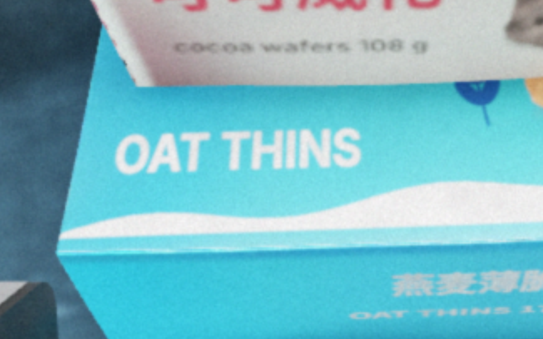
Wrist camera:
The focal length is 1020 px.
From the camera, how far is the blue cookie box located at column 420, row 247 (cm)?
19.0 cm
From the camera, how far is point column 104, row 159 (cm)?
20.7 cm
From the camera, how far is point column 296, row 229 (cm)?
19.4 cm
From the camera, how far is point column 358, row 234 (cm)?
19.2 cm
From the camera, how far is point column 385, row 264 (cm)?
19.6 cm
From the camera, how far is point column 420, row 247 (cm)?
19.0 cm
